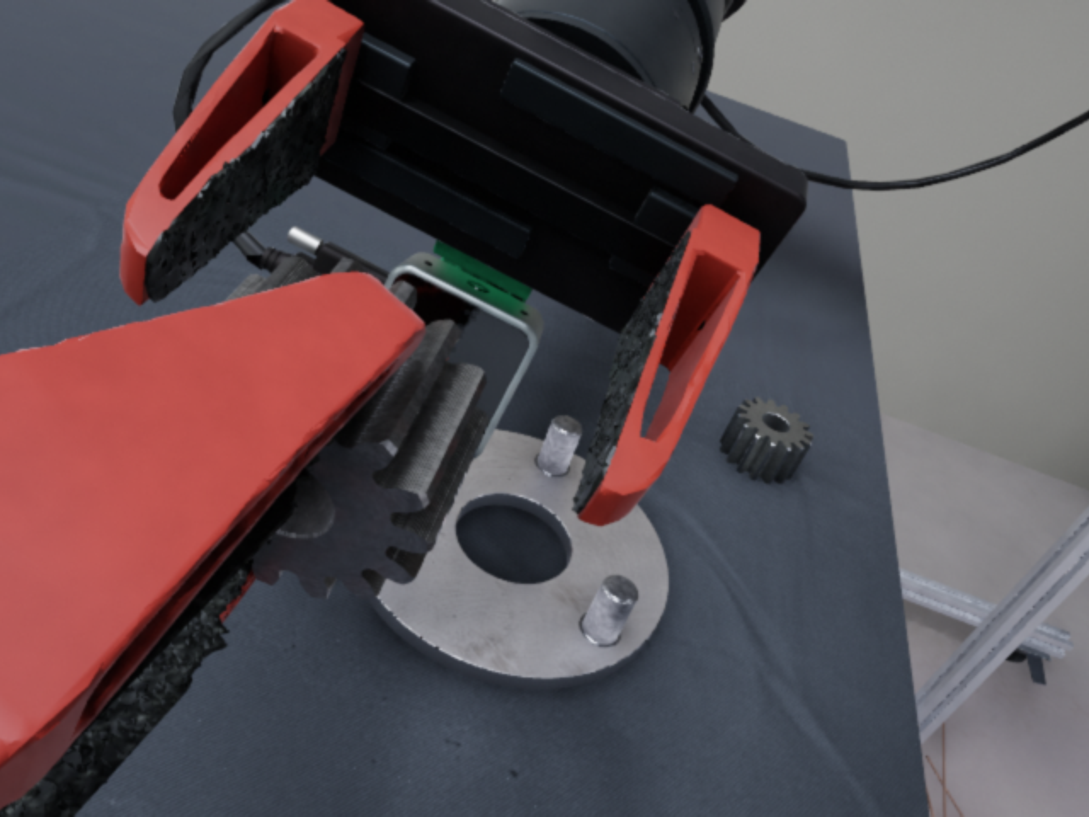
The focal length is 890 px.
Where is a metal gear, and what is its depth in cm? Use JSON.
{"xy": [752, 431], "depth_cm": 45.9}
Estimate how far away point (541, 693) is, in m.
0.329
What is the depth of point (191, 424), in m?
0.076
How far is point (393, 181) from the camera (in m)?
0.198
